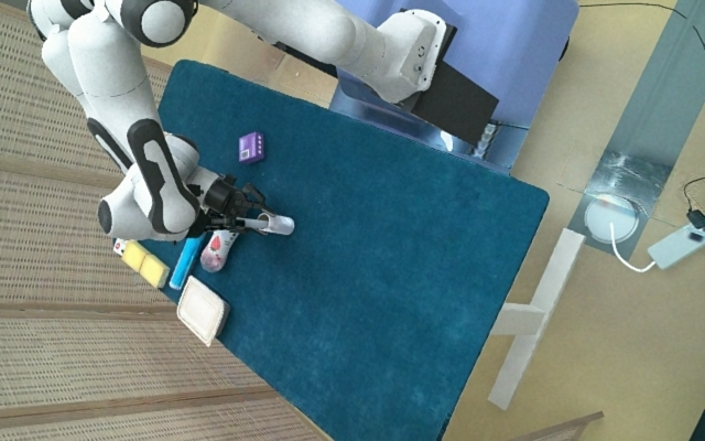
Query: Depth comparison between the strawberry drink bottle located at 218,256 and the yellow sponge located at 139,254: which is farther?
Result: the yellow sponge
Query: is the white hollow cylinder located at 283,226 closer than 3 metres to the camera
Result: Yep.
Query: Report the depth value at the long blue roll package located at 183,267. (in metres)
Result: Depth: 1.80 metres.
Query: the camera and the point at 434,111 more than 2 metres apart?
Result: Nope.
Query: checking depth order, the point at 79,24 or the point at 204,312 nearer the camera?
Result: That's the point at 79,24.
